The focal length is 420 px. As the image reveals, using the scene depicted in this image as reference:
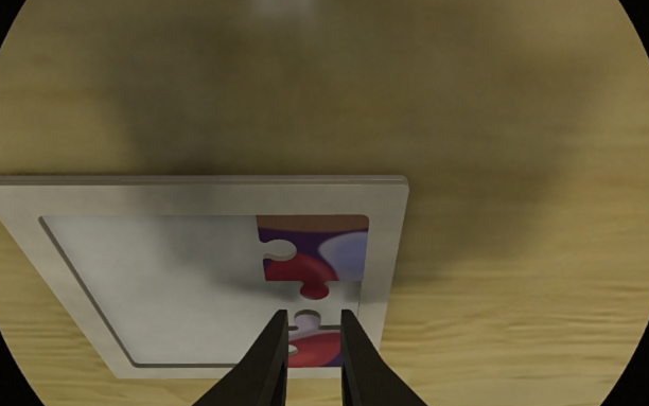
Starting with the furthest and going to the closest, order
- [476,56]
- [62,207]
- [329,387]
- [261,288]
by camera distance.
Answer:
[329,387], [261,288], [62,207], [476,56]

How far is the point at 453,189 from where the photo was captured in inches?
4.46

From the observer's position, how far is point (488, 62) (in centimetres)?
8.9

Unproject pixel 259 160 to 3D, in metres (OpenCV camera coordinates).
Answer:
(-0.017, -0.011, 0.106)

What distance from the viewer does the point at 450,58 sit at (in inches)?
3.48

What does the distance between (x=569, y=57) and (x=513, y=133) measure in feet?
0.065

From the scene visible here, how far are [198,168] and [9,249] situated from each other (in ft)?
0.238

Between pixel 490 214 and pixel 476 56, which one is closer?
pixel 476 56

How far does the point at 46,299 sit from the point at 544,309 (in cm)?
17.9

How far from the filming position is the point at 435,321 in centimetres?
15.9

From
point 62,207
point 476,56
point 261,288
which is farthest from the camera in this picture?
point 261,288

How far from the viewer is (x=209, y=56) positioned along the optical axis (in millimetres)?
88

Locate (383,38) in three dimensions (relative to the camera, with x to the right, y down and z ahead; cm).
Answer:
(1.2, -3.4, 8.5)

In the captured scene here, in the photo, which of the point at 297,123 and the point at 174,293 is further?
the point at 174,293

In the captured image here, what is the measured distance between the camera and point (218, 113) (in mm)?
97

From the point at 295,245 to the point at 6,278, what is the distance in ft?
0.327

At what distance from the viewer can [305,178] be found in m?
0.108

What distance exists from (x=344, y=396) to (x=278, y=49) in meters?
0.093

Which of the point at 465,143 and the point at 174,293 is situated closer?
the point at 465,143

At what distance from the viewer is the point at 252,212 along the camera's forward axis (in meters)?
0.112

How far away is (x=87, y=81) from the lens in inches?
3.58

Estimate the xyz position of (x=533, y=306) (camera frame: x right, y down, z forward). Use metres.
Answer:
(0.076, 0.038, 0.152)

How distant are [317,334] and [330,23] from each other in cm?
11.1
